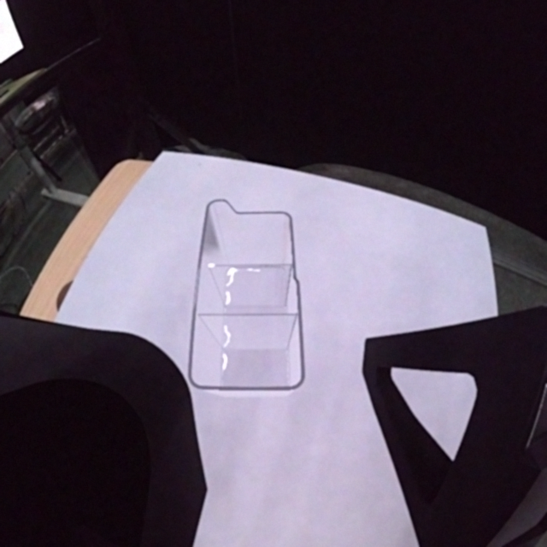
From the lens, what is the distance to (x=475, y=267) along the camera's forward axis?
285 mm

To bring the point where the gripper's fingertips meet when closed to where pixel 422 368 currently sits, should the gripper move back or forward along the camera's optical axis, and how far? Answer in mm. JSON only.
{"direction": "back", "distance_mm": 42}

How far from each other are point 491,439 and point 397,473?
40 mm

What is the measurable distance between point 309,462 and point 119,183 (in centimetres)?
44.4

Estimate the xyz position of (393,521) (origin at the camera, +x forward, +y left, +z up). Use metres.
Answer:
(0.162, -0.107, -0.221)

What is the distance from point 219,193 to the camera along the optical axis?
0.33 meters

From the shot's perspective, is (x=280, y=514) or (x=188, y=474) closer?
(x=188, y=474)

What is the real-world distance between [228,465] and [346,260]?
22.9 cm

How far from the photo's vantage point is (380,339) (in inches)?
3.22

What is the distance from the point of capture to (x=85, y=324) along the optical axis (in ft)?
0.81

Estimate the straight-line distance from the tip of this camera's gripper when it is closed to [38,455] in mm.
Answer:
79

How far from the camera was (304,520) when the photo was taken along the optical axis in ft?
0.55

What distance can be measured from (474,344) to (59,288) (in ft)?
1.32

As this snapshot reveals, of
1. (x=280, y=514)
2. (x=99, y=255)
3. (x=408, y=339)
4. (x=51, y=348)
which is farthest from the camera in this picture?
(x=99, y=255)

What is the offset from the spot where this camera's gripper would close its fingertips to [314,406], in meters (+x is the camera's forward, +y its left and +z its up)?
(0.120, -0.046, -0.083)

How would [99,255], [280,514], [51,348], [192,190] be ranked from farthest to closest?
[192,190] > [99,255] > [280,514] > [51,348]

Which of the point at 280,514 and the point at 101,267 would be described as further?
the point at 101,267

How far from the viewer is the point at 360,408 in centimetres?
21.6

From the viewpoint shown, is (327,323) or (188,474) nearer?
(188,474)

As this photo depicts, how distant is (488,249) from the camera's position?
0.981 feet

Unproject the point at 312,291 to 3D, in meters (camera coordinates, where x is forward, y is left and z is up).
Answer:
(0.270, -0.038, -0.018)

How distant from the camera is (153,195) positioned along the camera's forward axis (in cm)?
33.2

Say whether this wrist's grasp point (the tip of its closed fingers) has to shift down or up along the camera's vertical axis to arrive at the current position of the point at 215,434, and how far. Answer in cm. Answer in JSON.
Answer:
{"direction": "down", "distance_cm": 10.5}

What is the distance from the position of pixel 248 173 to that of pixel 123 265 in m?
0.19

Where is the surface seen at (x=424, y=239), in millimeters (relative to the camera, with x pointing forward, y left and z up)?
(303, -183, 41)

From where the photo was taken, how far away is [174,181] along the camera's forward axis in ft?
1.13

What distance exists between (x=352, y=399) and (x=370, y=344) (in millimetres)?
159
